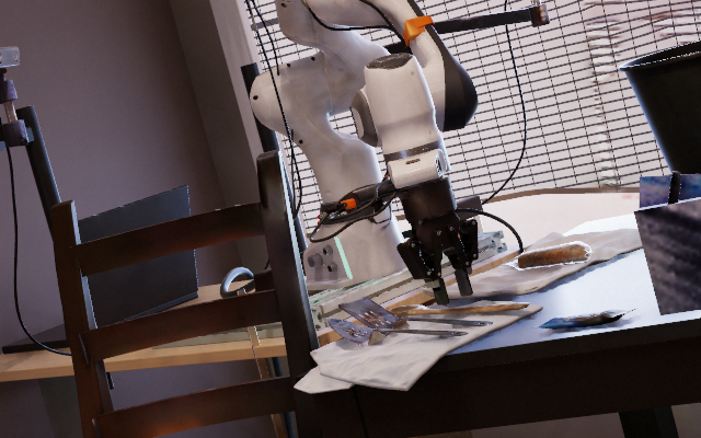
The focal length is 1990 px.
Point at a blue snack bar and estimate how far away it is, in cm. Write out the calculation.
Location: (566, 320)
Edge pixels: (534, 327), (626, 314)
Size in the image = √((626 - 534)² + (327 - 314)²) = 93 px
Actual size ≈ 12.7 cm
Depth = focal length · actual size / size in the image = 1990 · 12.7 / 93 = 271.8 cm
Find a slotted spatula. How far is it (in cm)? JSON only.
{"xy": [358, 309], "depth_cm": 288.3}
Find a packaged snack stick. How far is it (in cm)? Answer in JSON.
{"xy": [549, 254], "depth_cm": 309.2}
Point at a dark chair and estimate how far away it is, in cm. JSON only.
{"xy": [78, 302], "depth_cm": 308.2}
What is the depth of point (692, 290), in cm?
247.2
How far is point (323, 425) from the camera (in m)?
2.779
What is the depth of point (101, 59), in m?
4.400
